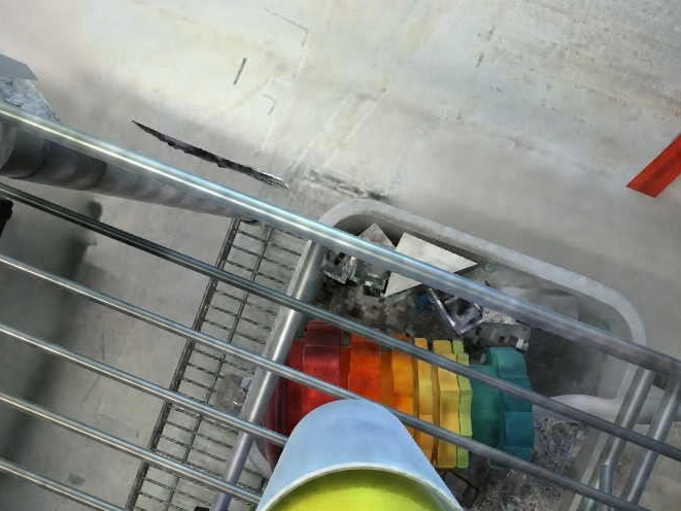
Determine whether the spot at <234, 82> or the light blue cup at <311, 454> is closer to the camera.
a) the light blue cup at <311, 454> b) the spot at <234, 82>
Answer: a) the light blue cup at <311, 454>
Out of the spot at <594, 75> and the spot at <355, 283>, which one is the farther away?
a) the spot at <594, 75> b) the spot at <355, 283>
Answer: a) the spot at <594, 75>
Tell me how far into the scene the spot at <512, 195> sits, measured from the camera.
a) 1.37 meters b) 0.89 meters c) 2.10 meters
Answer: b) 0.89 meters
